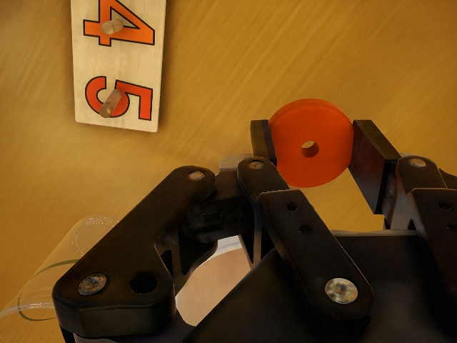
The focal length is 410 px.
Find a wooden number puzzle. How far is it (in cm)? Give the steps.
Location: (100, 61)
Endpoints: (72, 66), (162, 66)
Size in pixels = 162 - 72 = 90 px
True size ≈ 5.3 cm
Distance = focal length · true size / size in pixels = 410 · 5.3 / 90 = 24.1 cm
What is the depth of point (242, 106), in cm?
27.4
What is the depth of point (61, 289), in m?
0.08
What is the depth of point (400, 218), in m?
0.12
